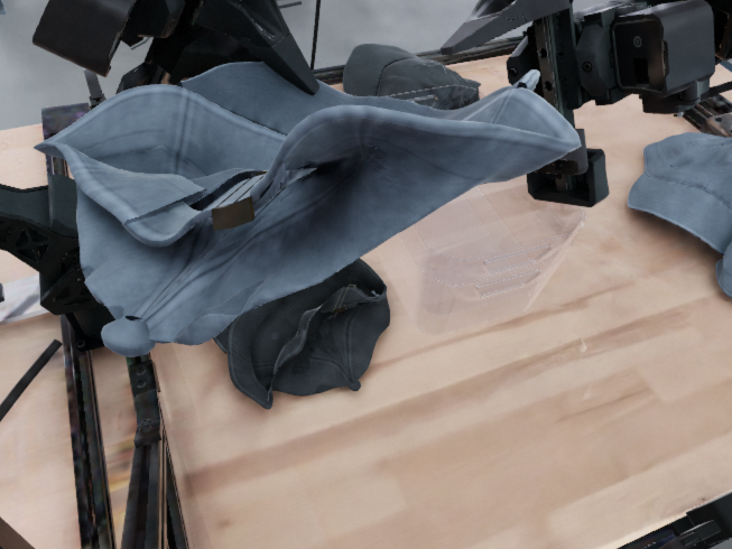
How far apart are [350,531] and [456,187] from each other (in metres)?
0.425

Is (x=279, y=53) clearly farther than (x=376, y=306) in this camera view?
No

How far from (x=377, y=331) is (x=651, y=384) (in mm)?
282

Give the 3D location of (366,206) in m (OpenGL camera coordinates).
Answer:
(0.000, 0.019, -0.160)

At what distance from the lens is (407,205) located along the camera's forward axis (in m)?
0.154

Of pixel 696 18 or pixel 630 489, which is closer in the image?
pixel 696 18

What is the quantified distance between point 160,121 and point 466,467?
416 mm

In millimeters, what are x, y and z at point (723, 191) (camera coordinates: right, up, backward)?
(440, 104, -740)

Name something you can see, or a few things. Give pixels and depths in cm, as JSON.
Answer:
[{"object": "blue grey hat", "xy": [176, 234], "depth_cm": 17.8}]

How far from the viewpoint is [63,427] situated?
21.30 inches

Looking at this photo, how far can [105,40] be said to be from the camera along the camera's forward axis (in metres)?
0.264

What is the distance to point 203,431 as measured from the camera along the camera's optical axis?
0.547 m

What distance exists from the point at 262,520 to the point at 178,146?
1.161ft

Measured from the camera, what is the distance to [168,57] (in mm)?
325

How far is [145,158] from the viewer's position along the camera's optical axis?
0.252 meters

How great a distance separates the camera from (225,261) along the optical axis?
0.600 ft

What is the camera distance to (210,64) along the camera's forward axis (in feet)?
1.064

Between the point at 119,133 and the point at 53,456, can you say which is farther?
the point at 53,456
